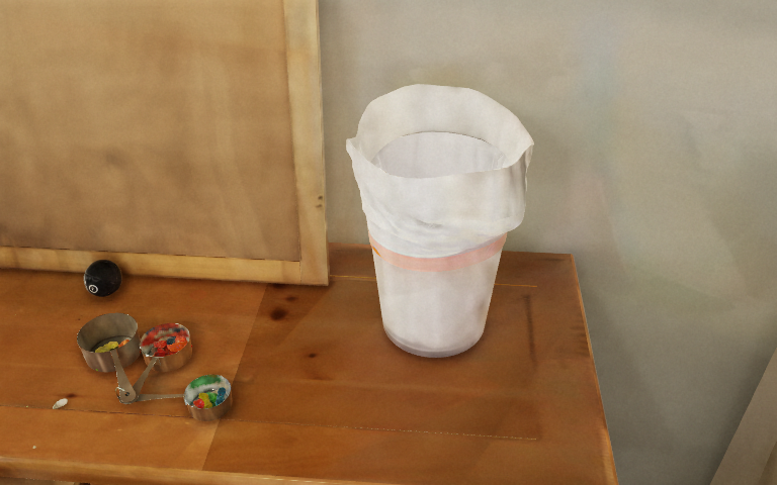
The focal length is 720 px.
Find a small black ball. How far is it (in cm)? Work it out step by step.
Position in the image: (106, 271)
Edge pixels: (103, 259), (103, 296)
Size in the image = 296 - 259 = 37 px
Real size ≈ 5.9 cm
Depth = focal length · real size / size in the image = 720 · 5.9 / 37 = 114.8 cm
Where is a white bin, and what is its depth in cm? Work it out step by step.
Position in the image: (426, 175)
Edge pixels: (427, 85), (480, 337)
Size in the image = √((480 - 427)² + (337 - 85)²) = 258 px
Real size ≈ 36.9 cm
Depth = focal length · real size / size in the image = 720 · 36.9 / 258 = 103.0 cm
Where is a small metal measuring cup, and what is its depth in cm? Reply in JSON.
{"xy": [188, 395], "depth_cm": 97.0}
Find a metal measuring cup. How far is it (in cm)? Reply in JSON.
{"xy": [108, 330], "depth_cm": 107.6}
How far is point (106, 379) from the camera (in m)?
1.015
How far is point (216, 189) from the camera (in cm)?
110.8
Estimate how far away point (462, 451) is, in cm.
91.2
